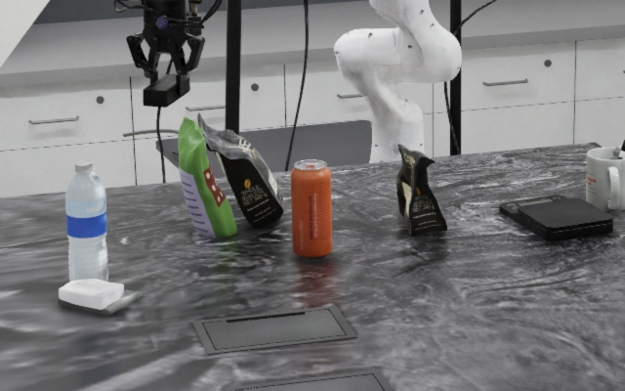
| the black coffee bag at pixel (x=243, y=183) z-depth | 3.1 meters. |
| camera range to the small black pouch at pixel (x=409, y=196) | 3.1 meters. |
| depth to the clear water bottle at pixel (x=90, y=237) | 2.8 meters. |
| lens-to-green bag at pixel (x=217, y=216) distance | 3.1 meters. |
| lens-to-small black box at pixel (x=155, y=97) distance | 3.1 meters. |
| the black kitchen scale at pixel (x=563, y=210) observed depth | 3.1 meters. |
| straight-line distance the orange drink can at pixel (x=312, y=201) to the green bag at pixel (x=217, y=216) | 0.2 meters. |
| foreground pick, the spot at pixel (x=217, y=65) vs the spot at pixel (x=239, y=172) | The spot at pixel (x=239, y=172). |
